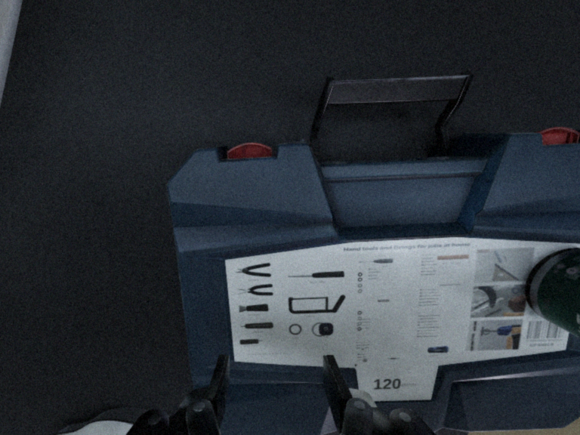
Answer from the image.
Pixel (572, 282) is how far from the camera? Answer: ~18.4 centimeters
Judging from the image, how far is pixel (396, 312) from pixel (411, 399)? Answer: ~8.8 centimeters
Depth of pixel (183, 331) from the viewer? Answer: ~29.0 centimeters
Between pixel (183, 331) and pixel (538, 240), how far is it? Answer: ~36.5 centimeters
Ranking pixel (538, 240) and pixel (368, 40) by distance from the camera, which comes out farther? Answer: pixel (368, 40)
Camera distance of pixel (411, 399)? Answer: ~22.6 centimeters
Estimate the distance that separates pixel (233, 170) and pixel (368, 40). Answer: ~20.4 centimeters
